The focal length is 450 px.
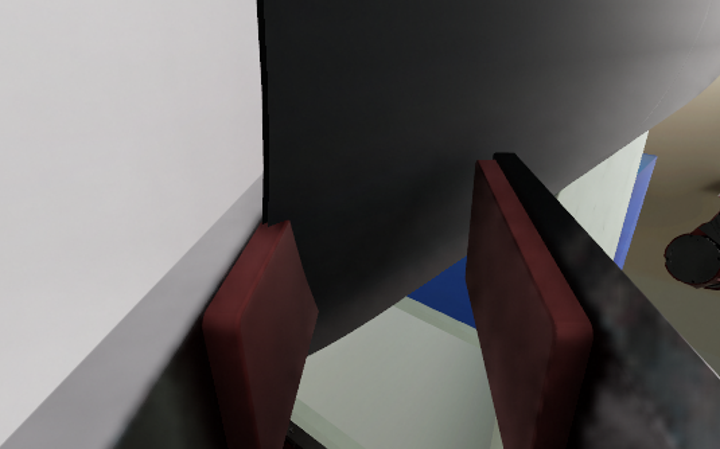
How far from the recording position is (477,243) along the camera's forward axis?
0.226 feet

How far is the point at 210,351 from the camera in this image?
0.125 ft

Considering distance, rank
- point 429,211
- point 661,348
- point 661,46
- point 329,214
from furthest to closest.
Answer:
point 661,46, point 429,211, point 329,214, point 661,348

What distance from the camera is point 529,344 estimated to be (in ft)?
0.135

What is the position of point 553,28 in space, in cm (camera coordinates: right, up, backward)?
(3.6, 3.6, -7.9)

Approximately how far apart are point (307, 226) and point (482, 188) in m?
0.027

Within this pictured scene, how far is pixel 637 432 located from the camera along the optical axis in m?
0.028

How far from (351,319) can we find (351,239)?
0.101ft

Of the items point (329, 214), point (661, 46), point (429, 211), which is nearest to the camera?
point (329, 214)

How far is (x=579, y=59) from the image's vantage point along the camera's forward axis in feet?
0.310

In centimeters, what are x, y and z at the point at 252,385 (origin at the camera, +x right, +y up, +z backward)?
(-0.9, -1.4, -4.1)

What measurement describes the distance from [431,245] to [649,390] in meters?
0.066

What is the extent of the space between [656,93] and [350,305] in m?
0.169

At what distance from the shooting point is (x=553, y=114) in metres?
0.100

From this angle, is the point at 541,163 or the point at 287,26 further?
the point at 541,163

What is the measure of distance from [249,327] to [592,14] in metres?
0.093

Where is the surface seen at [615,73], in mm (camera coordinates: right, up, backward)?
(71, 42, -119)

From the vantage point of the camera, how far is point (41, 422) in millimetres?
28

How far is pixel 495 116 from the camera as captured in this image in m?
0.078

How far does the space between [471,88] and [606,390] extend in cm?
4.8

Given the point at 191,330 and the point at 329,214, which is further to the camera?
the point at 329,214

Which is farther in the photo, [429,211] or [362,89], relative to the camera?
[429,211]

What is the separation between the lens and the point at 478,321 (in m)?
0.067
